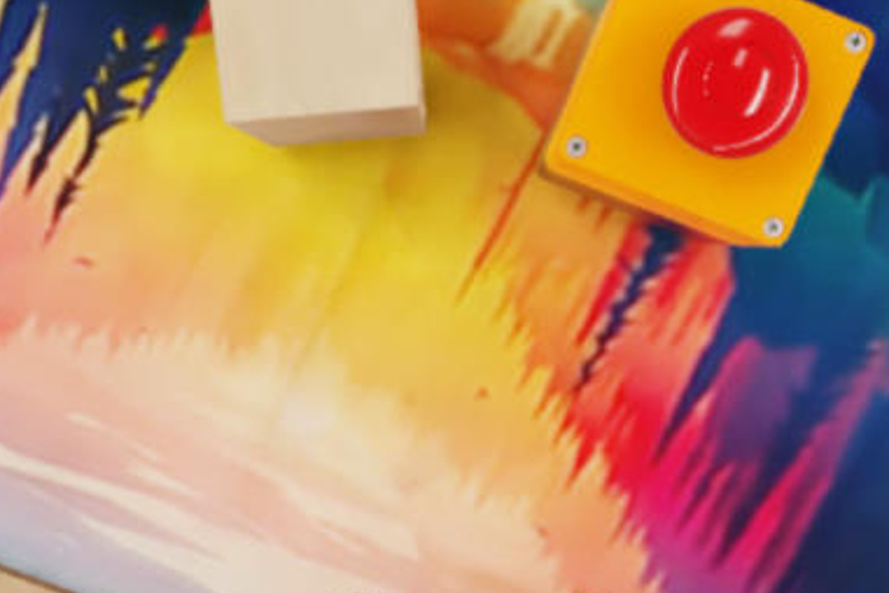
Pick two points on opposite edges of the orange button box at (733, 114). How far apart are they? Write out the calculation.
Actual size ≈ 7.9 cm
Endpoints: (581, 50), (824, 153)
Apparent size = sqrt((824 - 581)^2 + (153 - 50)^2) = 264 px
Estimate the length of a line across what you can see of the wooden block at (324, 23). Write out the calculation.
Actual size ≈ 5.9 cm
Endpoints: (214, 33), (417, 15)
Apparent size = sqrt((417 - 214)^2 + (33 - 15)^2) = 204 px
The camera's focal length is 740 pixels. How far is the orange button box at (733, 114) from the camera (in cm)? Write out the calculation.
Depth = focal length * actual size / apparent size = 740 * 7.9 / 264 = 22.1 cm
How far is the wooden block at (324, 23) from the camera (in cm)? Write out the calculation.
Depth = focal length * actual size / apparent size = 740 * 5.9 / 204 = 21.4 cm
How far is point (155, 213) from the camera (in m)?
0.280
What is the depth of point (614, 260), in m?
0.282
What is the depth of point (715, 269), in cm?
28.2
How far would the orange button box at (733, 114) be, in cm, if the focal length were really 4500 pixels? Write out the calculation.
Depth = focal length * actual size / apparent size = 4500 * 7.9 / 264 = 134.7 cm
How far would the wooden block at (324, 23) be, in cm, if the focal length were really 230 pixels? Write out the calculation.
Depth = focal length * actual size / apparent size = 230 * 5.9 / 204 = 6.7 cm
